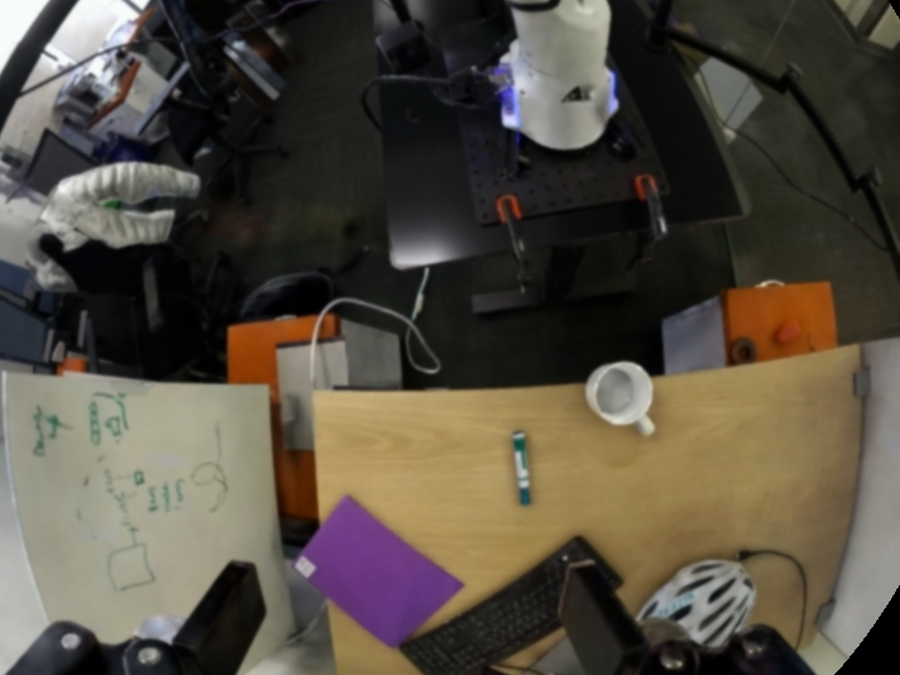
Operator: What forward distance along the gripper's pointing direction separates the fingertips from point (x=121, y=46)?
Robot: 0.136 metres or so.
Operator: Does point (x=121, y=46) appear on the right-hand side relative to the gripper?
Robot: No
